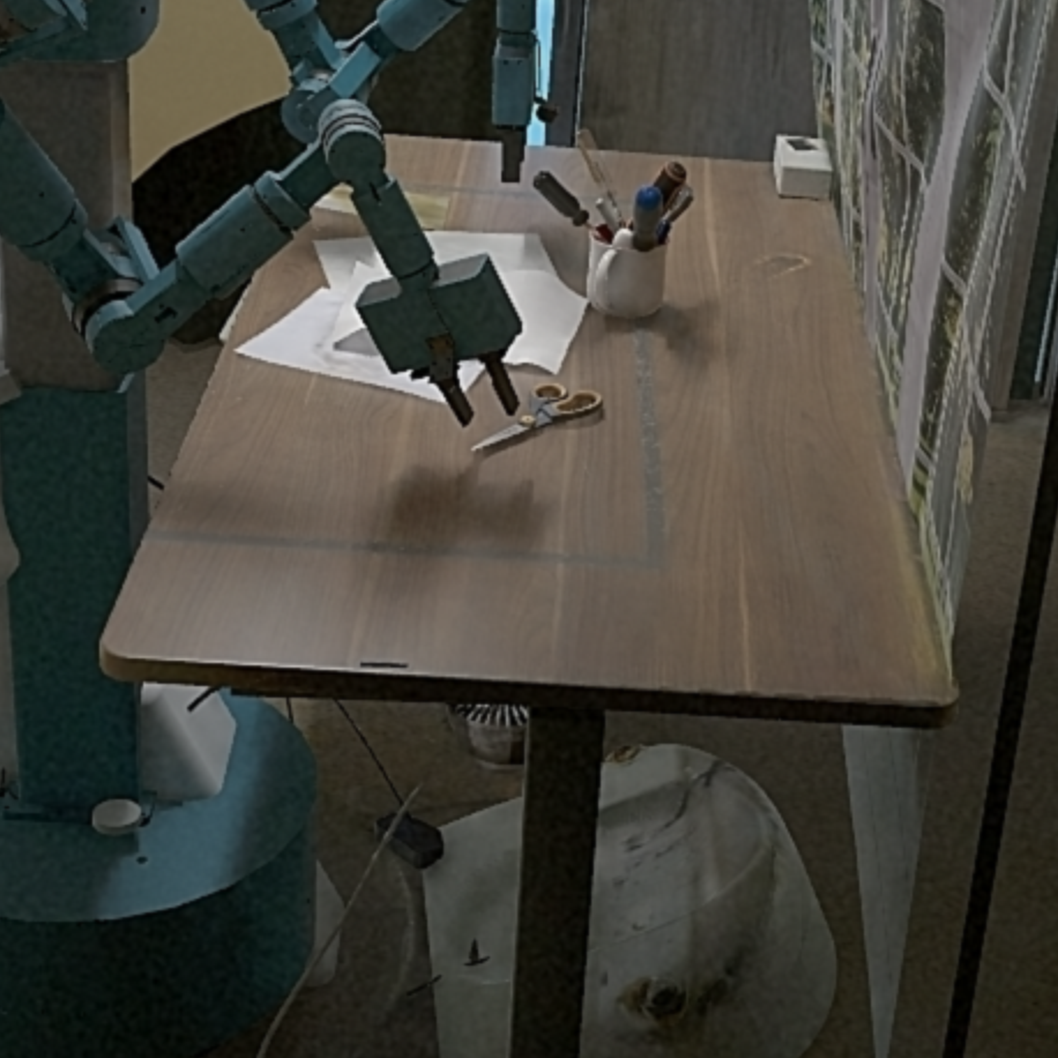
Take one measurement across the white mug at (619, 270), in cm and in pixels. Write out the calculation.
Real size ≈ 9.1 cm
Edges: (589, 268), (665, 275)
Size in pixels = √((665 - 589)² + (275 - 268)²) = 76 px
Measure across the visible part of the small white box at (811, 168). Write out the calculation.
Real size ≈ 8.5 cm
Edges: (774, 168), (833, 168)
Size in pixels = 833 - 774 = 59 px
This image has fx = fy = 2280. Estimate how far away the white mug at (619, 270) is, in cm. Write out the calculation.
Distance from the camera = focal length × real size / size in pixels = 2280 × 9.1 / 76 = 273.0 cm
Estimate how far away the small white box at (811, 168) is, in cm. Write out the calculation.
Distance from the camera = focal length × real size / size in pixels = 2280 × 8.5 / 59 = 328.5 cm
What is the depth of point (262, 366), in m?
2.512
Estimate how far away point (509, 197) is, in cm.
307.3
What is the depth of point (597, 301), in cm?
268.4
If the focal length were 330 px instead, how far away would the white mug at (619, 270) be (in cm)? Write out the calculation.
Distance from the camera = focal length × real size / size in pixels = 330 × 9.1 / 76 = 39.5 cm
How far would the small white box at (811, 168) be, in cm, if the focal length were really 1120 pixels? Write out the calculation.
Distance from the camera = focal length × real size / size in pixels = 1120 × 8.5 / 59 = 161.4 cm
